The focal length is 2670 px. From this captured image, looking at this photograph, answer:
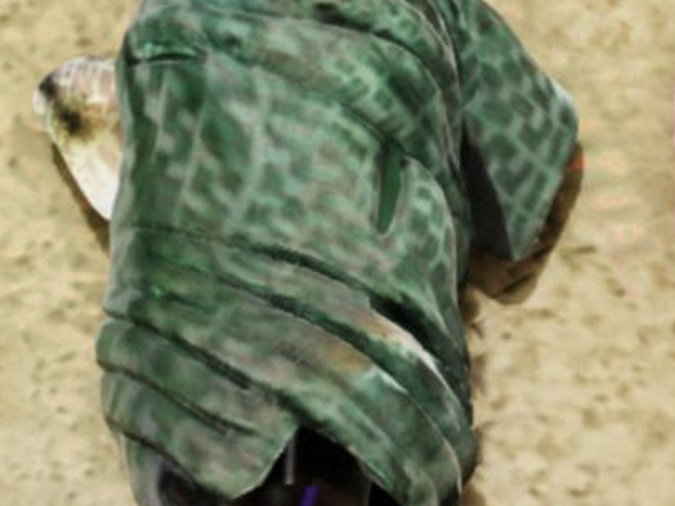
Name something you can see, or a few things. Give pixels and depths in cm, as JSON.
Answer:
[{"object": "green patterned cloth", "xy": [263, 364], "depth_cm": 46.7}]

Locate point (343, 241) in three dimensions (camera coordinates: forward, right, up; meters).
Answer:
(0.485, 0.001, 0.002)

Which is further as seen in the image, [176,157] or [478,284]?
[478,284]

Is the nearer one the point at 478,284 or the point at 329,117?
the point at 329,117

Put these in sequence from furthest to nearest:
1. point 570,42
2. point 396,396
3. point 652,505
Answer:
point 570,42, point 652,505, point 396,396

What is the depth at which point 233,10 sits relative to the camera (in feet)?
1.629

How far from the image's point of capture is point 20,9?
566mm

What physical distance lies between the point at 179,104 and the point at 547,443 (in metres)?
0.098

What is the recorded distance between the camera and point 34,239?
54.0 cm

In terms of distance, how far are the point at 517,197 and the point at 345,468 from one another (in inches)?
2.87

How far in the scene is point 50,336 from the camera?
1.740 ft

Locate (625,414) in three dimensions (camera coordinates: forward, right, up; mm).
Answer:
(521, 56, -32)

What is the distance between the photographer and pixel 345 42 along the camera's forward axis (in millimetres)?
493

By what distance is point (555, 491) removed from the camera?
51.4 cm

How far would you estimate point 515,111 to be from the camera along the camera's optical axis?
0.526 meters

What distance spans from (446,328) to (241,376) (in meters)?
0.051

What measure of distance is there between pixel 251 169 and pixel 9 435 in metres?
0.077

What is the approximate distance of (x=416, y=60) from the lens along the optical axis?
0.500 meters
